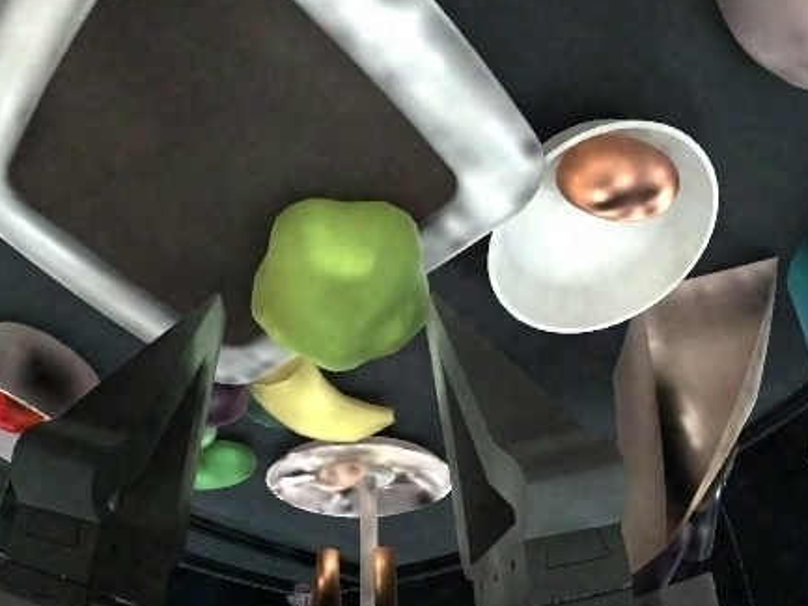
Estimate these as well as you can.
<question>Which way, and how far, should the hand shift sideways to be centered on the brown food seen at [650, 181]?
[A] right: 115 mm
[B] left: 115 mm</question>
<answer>A</answer>
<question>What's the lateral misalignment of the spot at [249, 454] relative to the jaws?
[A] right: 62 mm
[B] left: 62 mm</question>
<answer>B</answer>
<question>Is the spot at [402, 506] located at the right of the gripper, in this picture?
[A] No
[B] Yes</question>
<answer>B</answer>
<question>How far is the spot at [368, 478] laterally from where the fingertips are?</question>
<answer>Right: 19 mm</answer>
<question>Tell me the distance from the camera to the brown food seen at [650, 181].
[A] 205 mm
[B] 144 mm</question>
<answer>B</answer>
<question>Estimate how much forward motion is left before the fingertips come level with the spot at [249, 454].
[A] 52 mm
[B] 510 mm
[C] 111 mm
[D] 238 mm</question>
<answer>A</answer>
